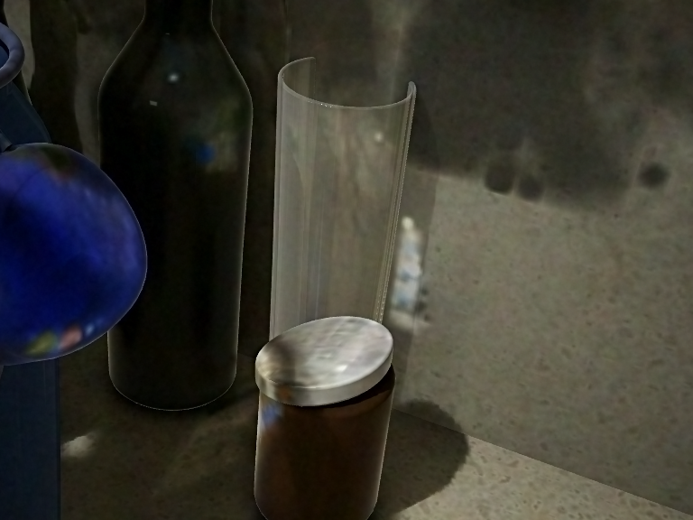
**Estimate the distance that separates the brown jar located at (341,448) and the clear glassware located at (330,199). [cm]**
About 11.5 cm.

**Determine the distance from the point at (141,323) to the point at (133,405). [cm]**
About 6.1 cm.

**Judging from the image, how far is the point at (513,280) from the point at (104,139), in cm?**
About 21.5 cm.

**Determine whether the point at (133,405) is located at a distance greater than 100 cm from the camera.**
No.

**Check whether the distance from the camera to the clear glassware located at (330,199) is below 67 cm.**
Yes.

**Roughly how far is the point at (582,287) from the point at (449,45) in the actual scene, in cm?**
About 13.7 cm.

